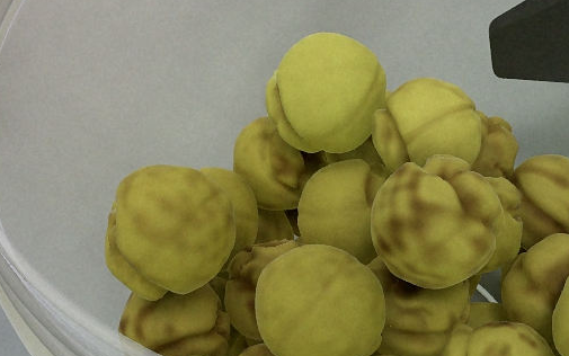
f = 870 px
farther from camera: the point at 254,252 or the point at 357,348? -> point at 254,252
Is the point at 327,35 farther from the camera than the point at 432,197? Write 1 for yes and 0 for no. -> 1
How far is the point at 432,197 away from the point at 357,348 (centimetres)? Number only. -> 2.6
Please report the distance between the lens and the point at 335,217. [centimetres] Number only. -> 15.5
